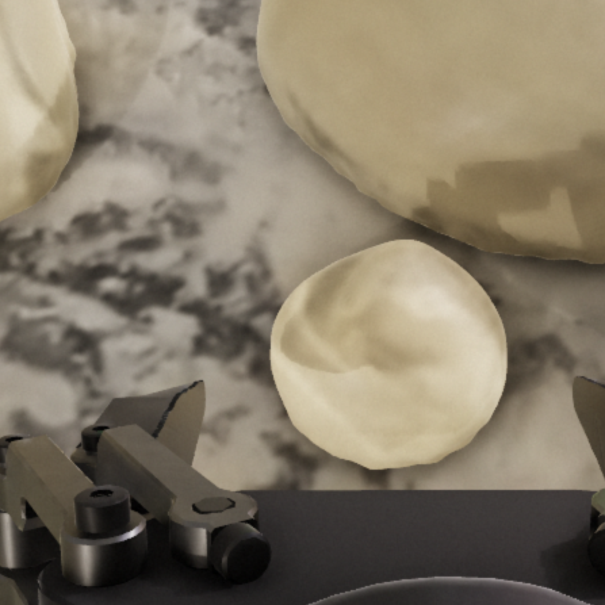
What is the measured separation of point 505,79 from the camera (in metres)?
0.253

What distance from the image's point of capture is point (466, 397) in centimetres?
24.8

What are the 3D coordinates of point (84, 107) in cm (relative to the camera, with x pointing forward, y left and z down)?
(32.2, 7.0, -6.3)

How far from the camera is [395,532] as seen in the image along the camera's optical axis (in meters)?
0.130

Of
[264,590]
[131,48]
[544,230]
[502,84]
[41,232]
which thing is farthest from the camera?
[131,48]

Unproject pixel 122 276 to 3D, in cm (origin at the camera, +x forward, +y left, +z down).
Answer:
(29.4, 5.2, -0.8)

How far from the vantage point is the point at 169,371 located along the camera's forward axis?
280 millimetres

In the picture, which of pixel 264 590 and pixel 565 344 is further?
pixel 565 344

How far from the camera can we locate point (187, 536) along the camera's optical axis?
120mm

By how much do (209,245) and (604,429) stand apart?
5.46 inches

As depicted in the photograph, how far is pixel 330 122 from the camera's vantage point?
0.288m

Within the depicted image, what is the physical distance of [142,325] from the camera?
287 mm

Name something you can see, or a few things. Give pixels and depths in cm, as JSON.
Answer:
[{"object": "small pale dough ball", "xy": [341, 344], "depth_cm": 24.6}]

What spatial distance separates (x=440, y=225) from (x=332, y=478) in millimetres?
81

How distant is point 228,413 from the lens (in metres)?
0.274

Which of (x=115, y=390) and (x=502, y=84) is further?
(x=115, y=390)

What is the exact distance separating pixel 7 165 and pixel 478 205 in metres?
0.134

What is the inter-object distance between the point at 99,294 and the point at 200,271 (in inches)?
1.17
